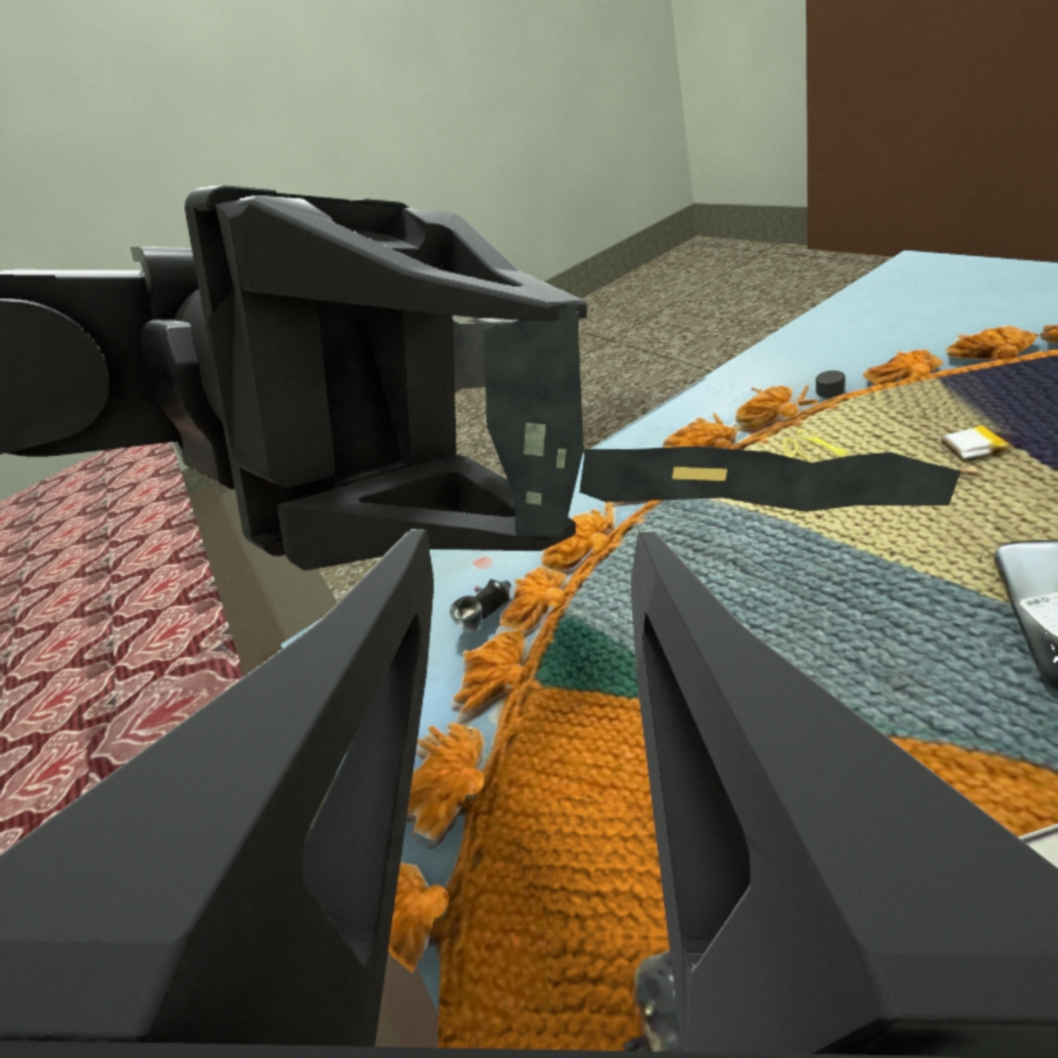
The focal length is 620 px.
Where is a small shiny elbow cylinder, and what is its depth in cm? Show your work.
Position in the image: (480, 609)
Edges: (455, 625), (505, 580)
Apparent size = √((505 − 455)² + (625 − 580)²) = 67 px
Physical size ≈ 3.4 cm
Distance = focal length × physical size / apparent size = 620 × 3.4 / 67 = 31.5 cm
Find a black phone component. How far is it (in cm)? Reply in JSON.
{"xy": [547, 458], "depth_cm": 13.8}
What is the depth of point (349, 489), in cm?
18.2
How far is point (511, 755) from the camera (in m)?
0.239
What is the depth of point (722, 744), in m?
0.065
